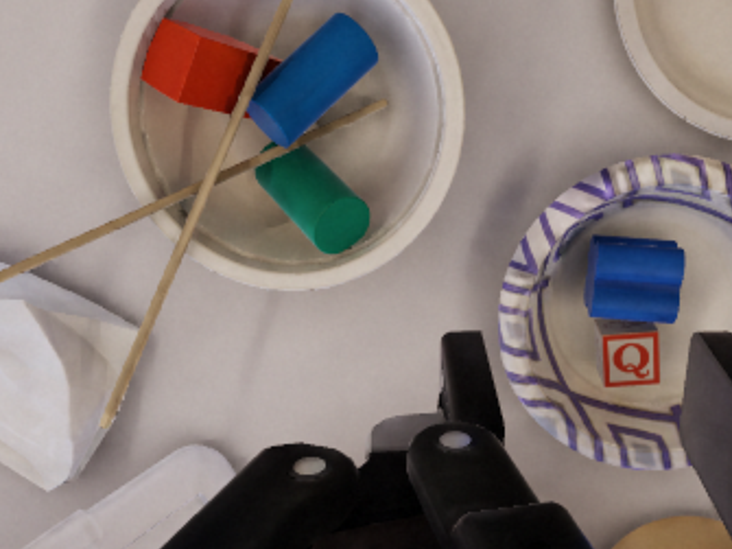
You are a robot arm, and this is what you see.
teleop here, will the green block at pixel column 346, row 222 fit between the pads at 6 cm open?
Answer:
yes
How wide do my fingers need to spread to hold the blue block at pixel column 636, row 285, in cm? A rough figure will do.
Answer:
Close to 4 cm.
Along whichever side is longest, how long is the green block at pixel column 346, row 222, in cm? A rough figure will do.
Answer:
Somewhere around 5 cm.
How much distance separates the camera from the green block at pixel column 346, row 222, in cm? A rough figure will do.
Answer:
About 43 cm.
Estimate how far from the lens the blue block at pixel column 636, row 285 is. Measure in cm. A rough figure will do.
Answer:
Somewhere near 45 cm.
